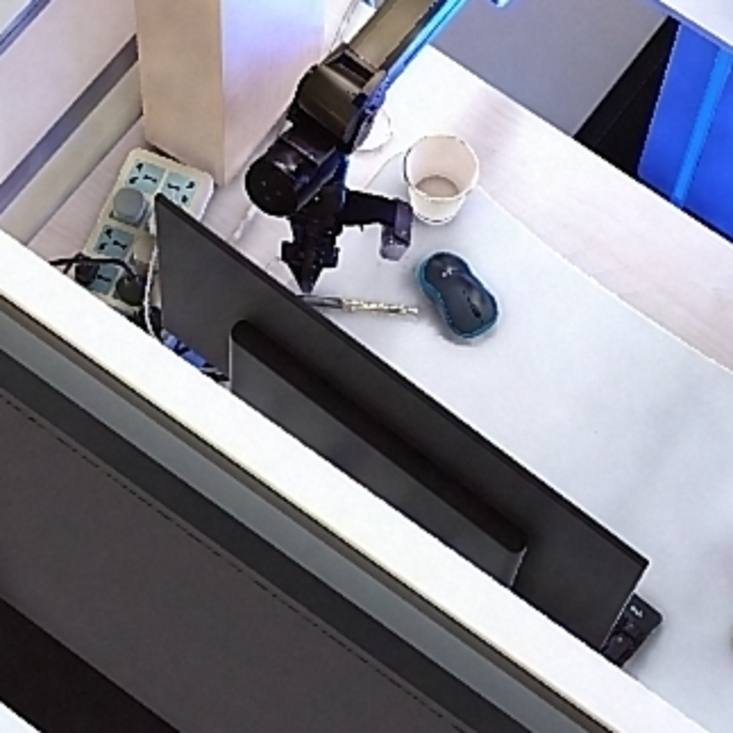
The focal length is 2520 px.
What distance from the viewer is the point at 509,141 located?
9.046 ft

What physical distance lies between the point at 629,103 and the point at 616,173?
0.747 m

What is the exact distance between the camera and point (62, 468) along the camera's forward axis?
8.412ft

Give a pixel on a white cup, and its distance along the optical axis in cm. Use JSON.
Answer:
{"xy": [427, 169], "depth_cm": 264.4}

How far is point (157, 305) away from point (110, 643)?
618 millimetres

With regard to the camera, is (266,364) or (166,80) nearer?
(266,364)

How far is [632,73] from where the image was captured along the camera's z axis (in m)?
3.518

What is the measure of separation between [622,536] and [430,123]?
20.73 inches

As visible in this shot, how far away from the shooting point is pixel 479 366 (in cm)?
259.5

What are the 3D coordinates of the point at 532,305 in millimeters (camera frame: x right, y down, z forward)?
(172, -64, 2623)

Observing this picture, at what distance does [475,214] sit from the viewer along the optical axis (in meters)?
2.658

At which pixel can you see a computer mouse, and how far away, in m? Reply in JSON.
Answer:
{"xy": [470, 307], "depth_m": 2.587}

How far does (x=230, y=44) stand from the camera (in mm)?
2452

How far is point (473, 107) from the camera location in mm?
2771

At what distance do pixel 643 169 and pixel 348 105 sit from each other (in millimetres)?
1092

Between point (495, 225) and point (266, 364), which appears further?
point (495, 225)

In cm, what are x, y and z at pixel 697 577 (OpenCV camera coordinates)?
(32.9, 20.9, 251.9)

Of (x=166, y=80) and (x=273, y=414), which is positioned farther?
(x=166, y=80)

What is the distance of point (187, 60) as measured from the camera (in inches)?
98.59
